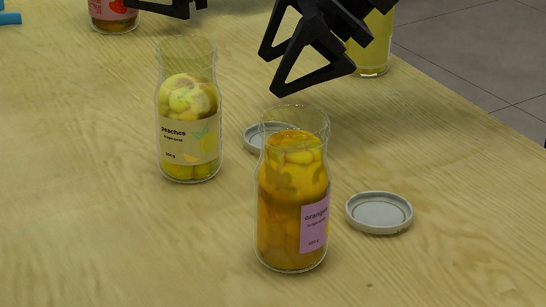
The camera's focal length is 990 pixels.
the orange jar seen at <284, 186> camera range (cm): 74.6
the spot at pixel <113, 248> camera distance (cm): 81.6
spatial distance the orange jar seen at <284, 186> to the spot at pixel <544, 117> (cm): 205.0
the spot at pixel <239, 138> range from camera (cm): 98.1
distant one of the spot at pixel <544, 117>, the spot at pixel <298, 130>: spot at pixel <544, 117>
distance from the spot at pixel <239, 138> to the spot at pixel <111, 86> (cm): 18.3
distance from camera to the spot at pixel <111, 86> (cm): 107.9
the spot at pixel <249, 215> distance to camera (cm): 86.1
